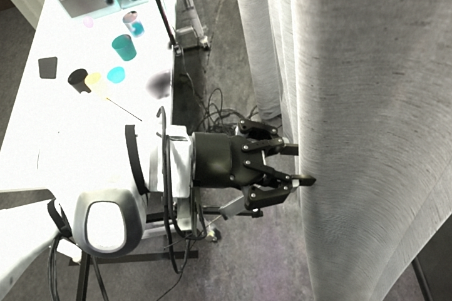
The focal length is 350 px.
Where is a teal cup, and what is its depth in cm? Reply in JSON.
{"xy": [124, 51], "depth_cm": 185.4}
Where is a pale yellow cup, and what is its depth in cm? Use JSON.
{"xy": [99, 82], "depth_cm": 172.2}
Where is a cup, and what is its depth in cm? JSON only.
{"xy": [133, 22], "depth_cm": 190.0}
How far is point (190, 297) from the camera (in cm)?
202.7
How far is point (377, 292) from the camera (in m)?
0.645
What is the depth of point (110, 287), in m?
2.181
